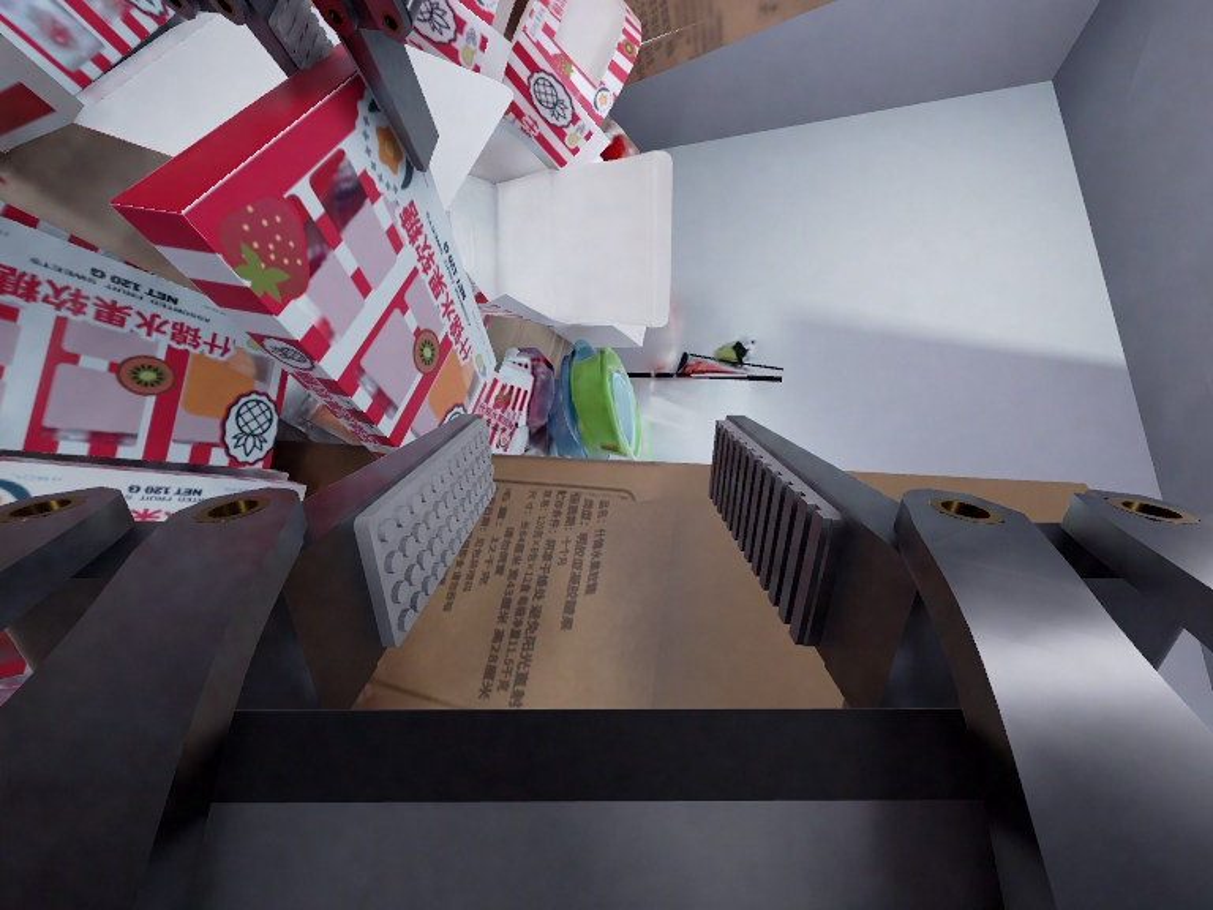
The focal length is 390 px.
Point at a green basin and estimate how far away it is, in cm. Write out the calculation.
Pixel: (600, 367)
Edges: (590, 357), (623, 456)
Apparent size = sqrt((623 - 590)^2 + (456 - 357)^2) = 104 px
Physical size ≈ 23.7 cm
Distance from the camera = focal length * physical size / apparent size = 390 * 23.7 / 104 = 88.9 cm
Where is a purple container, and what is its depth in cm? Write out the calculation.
Pixel: (526, 375)
Edges: (526, 347), (526, 426)
Apparent size = 426 - 347 = 79 px
Physical size ≈ 17.5 cm
Distance from the camera = focal length * physical size / apparent size = 390 * 17.5 / 79 = 86.4 cm
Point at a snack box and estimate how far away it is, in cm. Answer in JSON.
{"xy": [371, 286], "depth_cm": 18.6}
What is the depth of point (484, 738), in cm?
2.3
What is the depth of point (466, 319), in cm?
28.1
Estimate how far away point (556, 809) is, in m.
0.020
